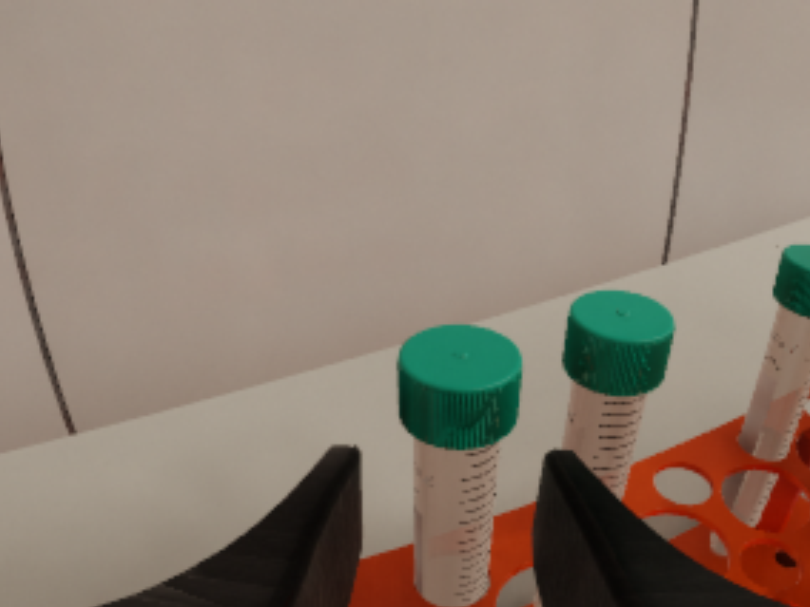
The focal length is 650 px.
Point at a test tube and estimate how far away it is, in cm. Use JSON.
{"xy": [460, 491], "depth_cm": 11.7}
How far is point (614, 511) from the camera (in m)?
0.091
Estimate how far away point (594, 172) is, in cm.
40.0
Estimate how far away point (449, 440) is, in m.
0.108
